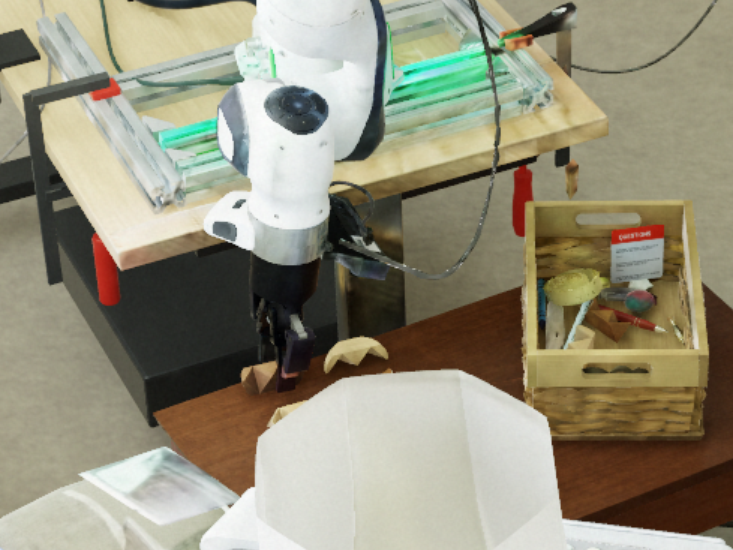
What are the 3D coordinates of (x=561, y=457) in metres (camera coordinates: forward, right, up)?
(2.913, 0.210, -0.197)

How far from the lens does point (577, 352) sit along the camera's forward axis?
2865 mm

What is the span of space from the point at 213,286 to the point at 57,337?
1.178 ft

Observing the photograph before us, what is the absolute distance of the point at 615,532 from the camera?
2.449m

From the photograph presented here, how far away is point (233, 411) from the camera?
299.9cm

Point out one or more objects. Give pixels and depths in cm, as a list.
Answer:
- paper [152,477]: 271.8 cm
- quiz card [643,246]: 311.7 cm
- yellow tape measure [574,283]: 309.2 cm

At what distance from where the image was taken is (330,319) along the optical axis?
3.749 meters

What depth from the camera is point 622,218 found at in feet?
14.029

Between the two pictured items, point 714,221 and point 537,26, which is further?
point 714,221

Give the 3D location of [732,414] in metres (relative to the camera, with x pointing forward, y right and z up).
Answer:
(2.964, 0.402, -0.153)

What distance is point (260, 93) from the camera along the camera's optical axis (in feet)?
9.422

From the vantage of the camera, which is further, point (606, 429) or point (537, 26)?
point (537, 26)

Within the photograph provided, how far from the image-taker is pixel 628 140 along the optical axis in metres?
4.457

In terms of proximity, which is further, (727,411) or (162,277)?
(162,277)

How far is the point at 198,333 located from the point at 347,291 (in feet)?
1.969

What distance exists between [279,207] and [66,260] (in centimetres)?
112.3

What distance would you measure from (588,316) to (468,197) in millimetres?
1264

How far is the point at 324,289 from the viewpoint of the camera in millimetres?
3806
